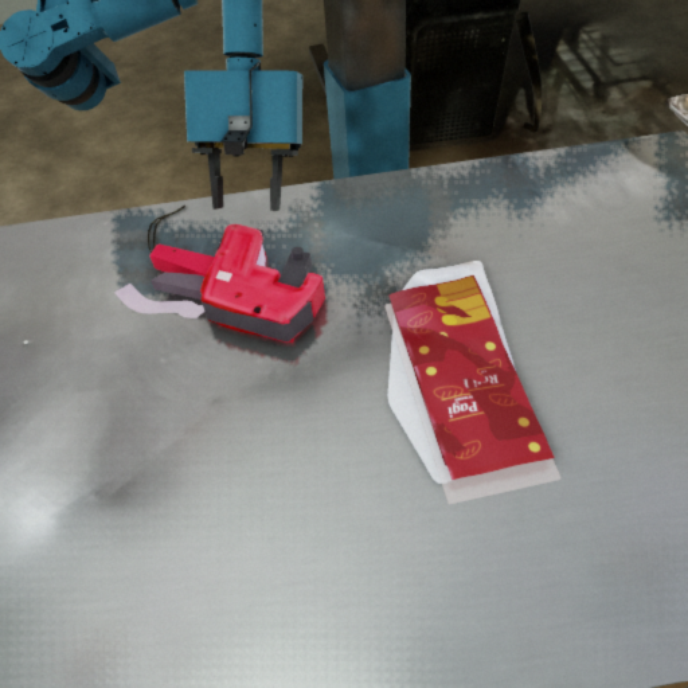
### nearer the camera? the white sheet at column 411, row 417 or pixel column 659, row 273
the white sheet at column 411, row 417

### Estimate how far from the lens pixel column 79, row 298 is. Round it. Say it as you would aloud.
eighty-five centimetres

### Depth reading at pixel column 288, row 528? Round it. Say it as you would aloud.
sixty-four centimetres

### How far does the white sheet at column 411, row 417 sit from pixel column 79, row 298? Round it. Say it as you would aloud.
forty-seven centimetres

